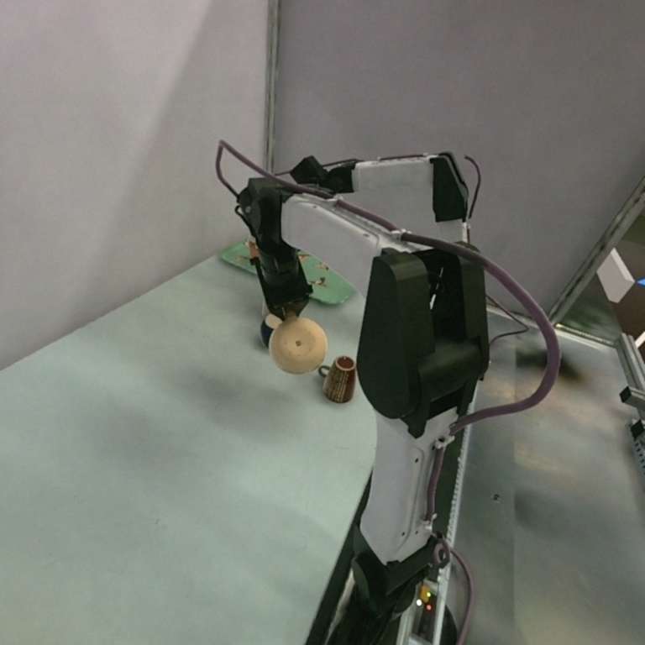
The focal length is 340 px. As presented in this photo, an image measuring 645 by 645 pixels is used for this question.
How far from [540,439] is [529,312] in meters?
0.65

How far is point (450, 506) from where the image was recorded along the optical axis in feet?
1.88

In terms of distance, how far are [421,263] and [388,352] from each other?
6.7 centimetres

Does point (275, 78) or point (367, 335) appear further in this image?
point (275, 78)

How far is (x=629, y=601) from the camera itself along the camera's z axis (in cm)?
50.3

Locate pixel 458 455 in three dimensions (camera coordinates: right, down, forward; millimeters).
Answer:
(261, 255, 653)

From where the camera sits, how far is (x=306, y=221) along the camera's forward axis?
0.35 meters

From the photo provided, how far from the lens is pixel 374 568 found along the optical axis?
1.240 ft

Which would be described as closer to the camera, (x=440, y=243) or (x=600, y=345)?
(x=440, y=243)

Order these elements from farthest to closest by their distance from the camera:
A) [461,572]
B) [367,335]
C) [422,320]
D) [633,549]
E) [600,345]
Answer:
[600,345], [633,549], [461,572], [367,335], [422,320]

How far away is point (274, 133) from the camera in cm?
114.5

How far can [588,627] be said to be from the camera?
471mm

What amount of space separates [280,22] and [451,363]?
3.802 ft

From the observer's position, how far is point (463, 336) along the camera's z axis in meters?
0.27

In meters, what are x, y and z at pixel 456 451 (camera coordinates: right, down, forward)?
(0.259, 0.249, 0.659)

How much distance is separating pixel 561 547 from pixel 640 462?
0.995 feet

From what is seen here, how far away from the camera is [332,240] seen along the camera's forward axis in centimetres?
31.8
